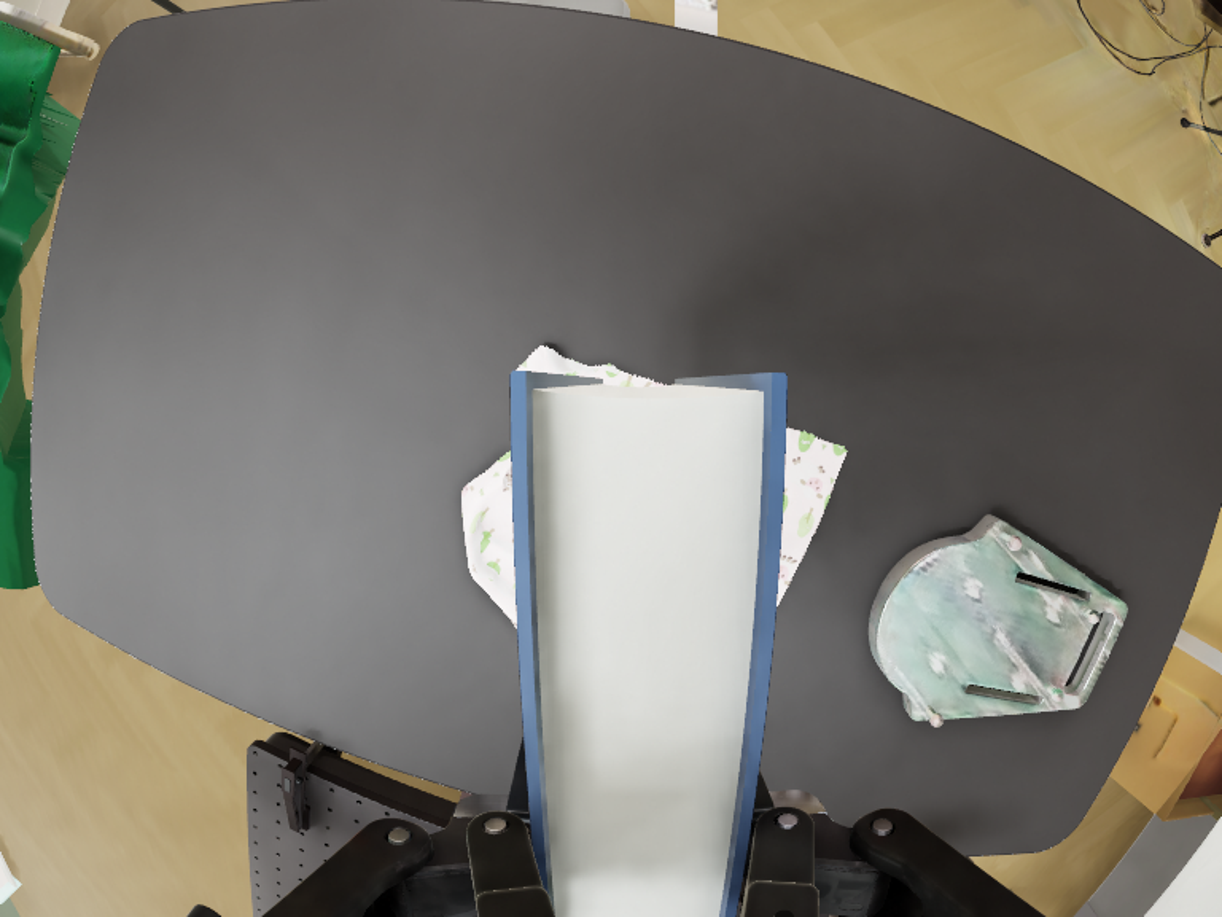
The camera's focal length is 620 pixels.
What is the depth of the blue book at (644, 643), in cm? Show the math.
Real size ≈ 4.3 cm
Edges: (517, 643), (772, 643)
Size in the image = 772 - 517 = 255 px
Distance = focal length · real size / size in the image = 620 · 4.3 / 255 = 10.5 cm
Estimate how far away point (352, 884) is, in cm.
8.2
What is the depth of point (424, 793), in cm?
54.5
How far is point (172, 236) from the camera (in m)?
0.448
